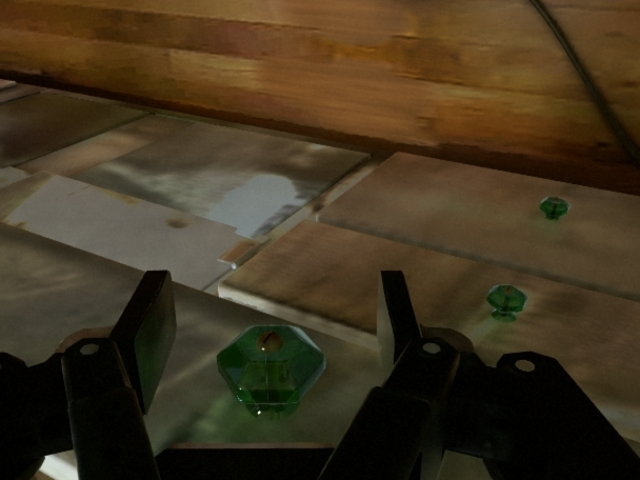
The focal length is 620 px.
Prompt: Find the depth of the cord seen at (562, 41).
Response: 0.797 metres.

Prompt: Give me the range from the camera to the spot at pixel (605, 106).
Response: Its depth is about 0.807 metres.

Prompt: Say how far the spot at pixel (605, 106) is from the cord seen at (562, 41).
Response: About 0.102 metres, straight-line.

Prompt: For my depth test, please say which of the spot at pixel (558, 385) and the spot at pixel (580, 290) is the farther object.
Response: Looks like the spot at pixel (580, 290).

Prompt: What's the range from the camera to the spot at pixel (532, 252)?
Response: Its depth is about 0.613 metres.

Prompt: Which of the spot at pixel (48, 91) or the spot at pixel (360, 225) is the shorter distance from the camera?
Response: The spot at pixel (360, 225) is nearer the lens.

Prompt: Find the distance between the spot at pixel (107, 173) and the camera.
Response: Looks like 0.834 metres.

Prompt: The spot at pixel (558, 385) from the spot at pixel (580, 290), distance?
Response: It comes to 0.456 metres.

